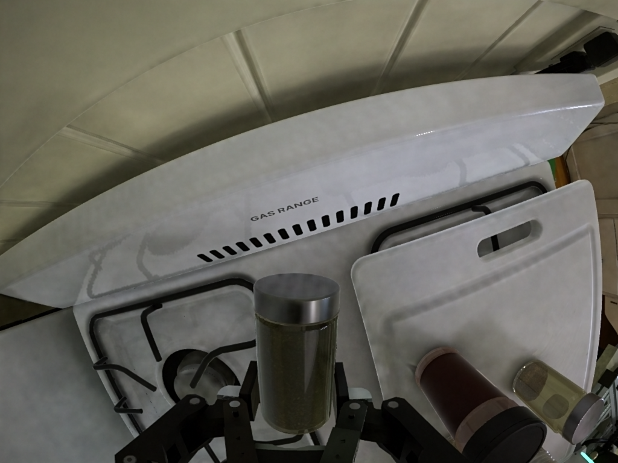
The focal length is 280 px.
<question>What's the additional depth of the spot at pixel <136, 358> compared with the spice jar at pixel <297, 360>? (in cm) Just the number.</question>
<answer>15.1</answer>
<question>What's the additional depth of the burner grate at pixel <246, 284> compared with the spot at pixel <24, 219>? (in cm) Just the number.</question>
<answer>11.0</answer>
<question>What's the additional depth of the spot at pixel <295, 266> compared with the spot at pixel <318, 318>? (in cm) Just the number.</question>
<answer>12.0</answer>
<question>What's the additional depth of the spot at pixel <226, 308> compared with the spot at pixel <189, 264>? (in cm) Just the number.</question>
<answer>6.2</answer>
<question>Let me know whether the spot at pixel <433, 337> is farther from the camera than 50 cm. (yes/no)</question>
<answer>no</answer>
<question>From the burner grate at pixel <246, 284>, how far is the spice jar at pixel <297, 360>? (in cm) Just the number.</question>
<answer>13.0</answer>
